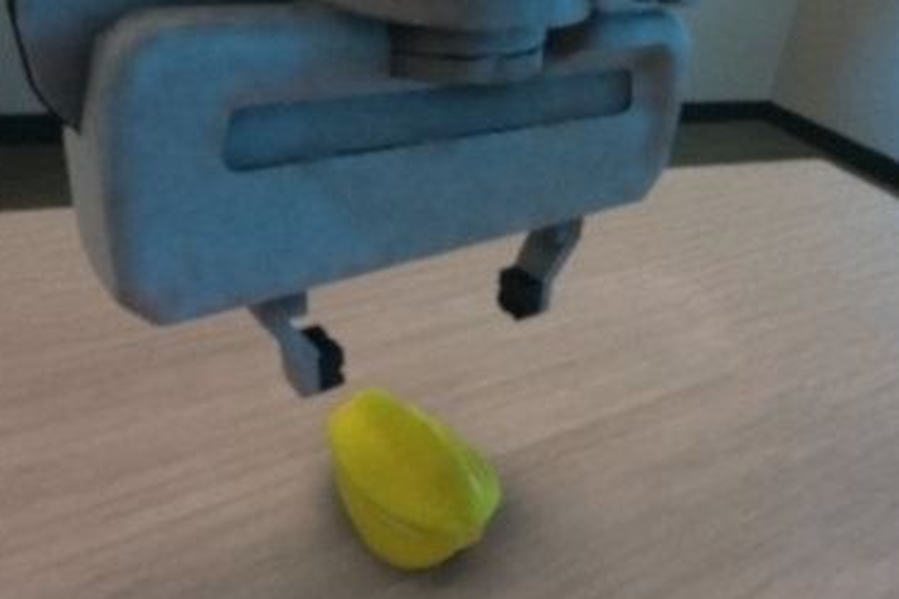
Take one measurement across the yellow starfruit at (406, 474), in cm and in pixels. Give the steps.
Physical span: about 6.0 cm
Edges: (356, 526), (450, 431)
Span in the image = sqrt((450 - 356)^2 + (526 - 431)^2) = 134 px
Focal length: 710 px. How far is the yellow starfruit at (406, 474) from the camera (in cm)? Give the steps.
Distance from the camera = focal length * physical span / span in the image = 710 * 6.0 / 134 = 31.8 cm
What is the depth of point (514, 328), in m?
0.481
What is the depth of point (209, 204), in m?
0.173
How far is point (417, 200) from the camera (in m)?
0.213
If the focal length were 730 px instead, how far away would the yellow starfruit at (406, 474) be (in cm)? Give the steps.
Distance from the camera = focal length * physical span / span in the image = 730 * 6.0 / 134 = 32.7 cm
